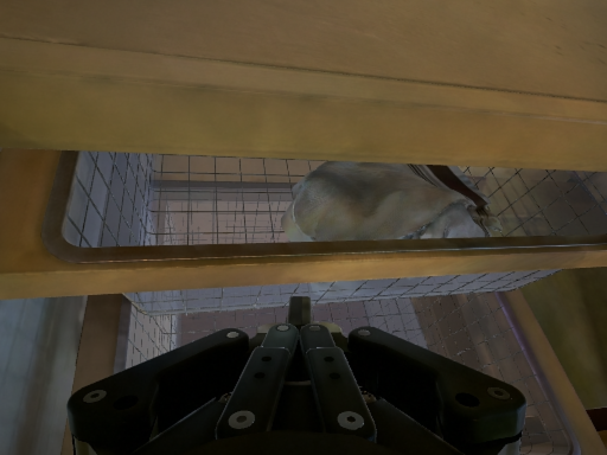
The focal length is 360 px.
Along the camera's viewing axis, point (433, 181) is 544 mm out.
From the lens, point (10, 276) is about 200 mm away.
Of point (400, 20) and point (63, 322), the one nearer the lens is point (400, 20).
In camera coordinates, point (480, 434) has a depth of 91 mm.
